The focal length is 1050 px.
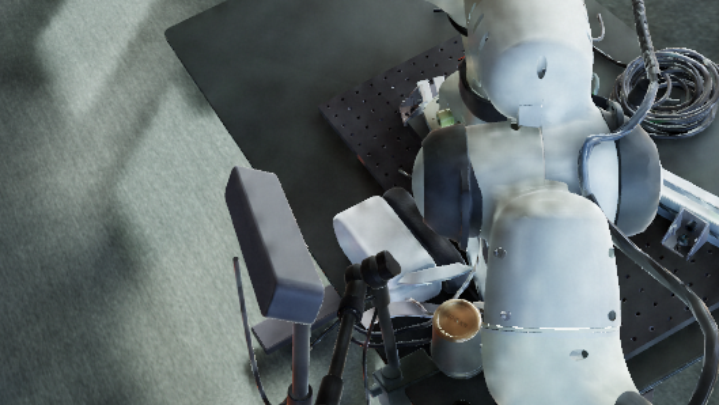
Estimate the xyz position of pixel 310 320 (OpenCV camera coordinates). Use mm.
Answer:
(-32, 75, 672)

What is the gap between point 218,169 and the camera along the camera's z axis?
2.736 m

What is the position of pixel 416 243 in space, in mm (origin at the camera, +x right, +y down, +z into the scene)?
(70, 52, 1322)

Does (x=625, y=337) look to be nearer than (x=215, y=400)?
Yes

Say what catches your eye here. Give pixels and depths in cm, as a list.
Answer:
- coiled cable (670, 65): 152.0 cm
- metal cup (458, 315): 124.2 cm

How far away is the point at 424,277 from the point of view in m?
1.272

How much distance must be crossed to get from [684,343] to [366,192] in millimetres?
471

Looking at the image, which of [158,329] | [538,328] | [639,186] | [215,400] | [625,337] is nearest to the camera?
[538,328]

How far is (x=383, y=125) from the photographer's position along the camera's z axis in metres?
1.561

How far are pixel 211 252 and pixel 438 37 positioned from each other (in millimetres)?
1056

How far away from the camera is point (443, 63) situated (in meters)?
1.632

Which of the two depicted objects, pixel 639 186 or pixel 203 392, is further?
pixel 203 392

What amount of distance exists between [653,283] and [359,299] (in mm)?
433

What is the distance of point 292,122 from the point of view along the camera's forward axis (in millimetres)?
1613

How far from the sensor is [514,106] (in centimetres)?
93.8

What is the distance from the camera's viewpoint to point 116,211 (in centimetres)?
268.6

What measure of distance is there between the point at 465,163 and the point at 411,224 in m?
0.437

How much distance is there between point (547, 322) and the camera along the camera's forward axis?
0.829m
